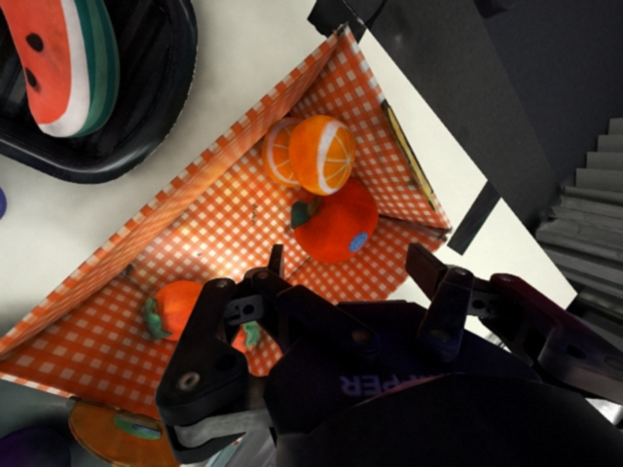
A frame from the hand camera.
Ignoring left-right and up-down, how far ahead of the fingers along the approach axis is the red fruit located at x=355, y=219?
2.0 centimetres.
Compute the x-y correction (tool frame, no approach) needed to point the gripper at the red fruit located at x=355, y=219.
1.3 centimetres to the right, then 1.5 centimetres up.
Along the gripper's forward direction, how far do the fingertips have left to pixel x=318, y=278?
5.7 centimetres.
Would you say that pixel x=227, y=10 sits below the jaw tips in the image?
No.
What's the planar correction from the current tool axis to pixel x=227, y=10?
8.5 centimetres to the left, then 16.7 centimetres up.
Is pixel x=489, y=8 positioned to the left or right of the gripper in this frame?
Right.
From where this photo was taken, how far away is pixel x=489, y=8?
23.4 centimetres.
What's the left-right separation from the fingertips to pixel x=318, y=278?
1.3 centimetres to the left.
